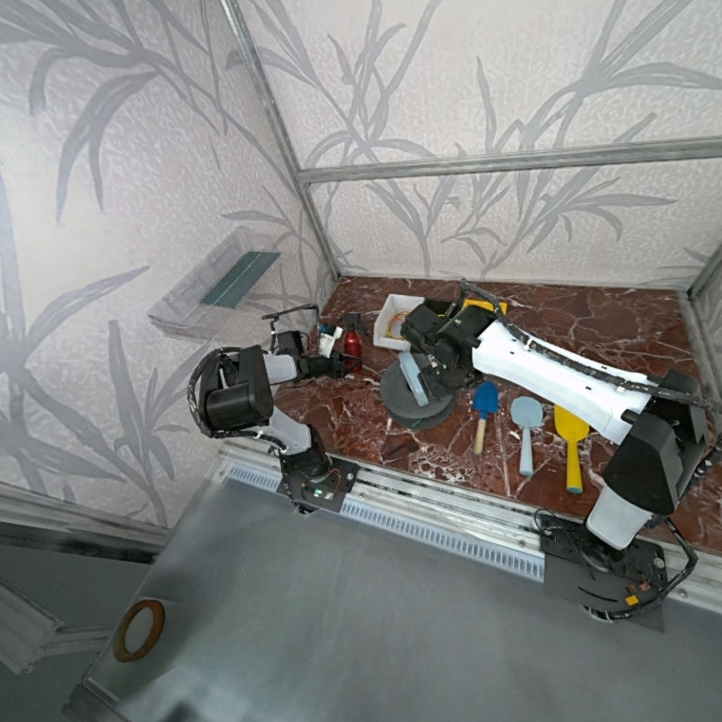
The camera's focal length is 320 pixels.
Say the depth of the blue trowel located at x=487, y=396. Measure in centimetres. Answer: Maybe 80.8 cm.
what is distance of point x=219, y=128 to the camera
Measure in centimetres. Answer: Estimated at 79.3 cm.
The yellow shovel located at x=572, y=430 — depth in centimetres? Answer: It's roughly 69.1 cm from the lens.
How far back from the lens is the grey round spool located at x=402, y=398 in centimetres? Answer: It's roughly 80.2 cm from the lens.
